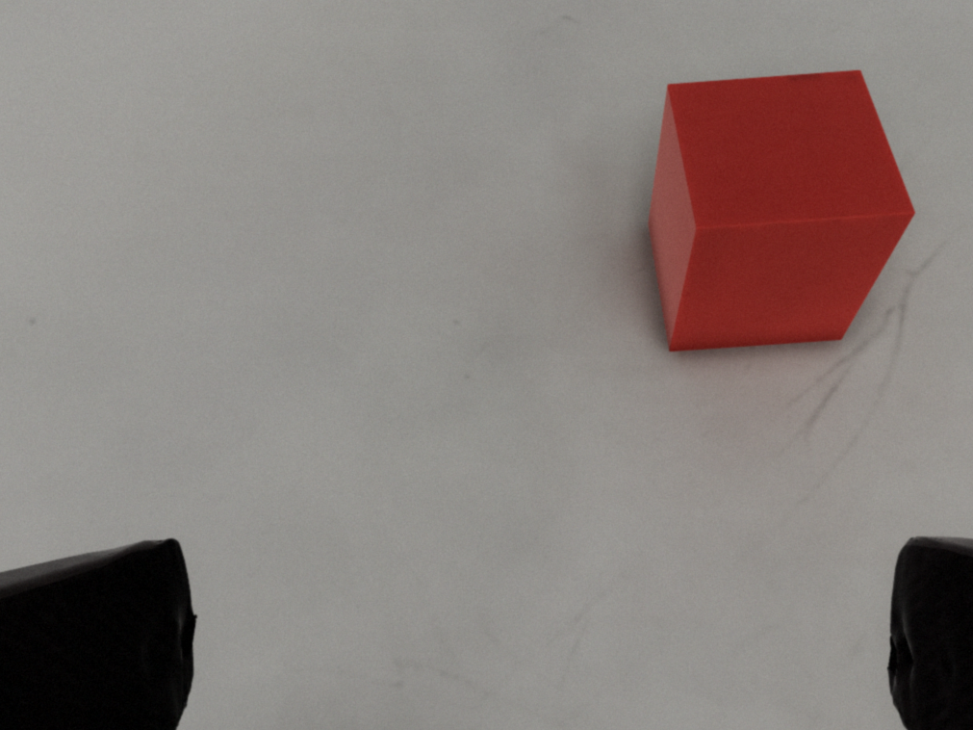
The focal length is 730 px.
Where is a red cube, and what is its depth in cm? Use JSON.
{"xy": [804, 196], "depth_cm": 17.1}
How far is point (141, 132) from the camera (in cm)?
26.5
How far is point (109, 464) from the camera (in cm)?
20.5
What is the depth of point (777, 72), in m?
0.264
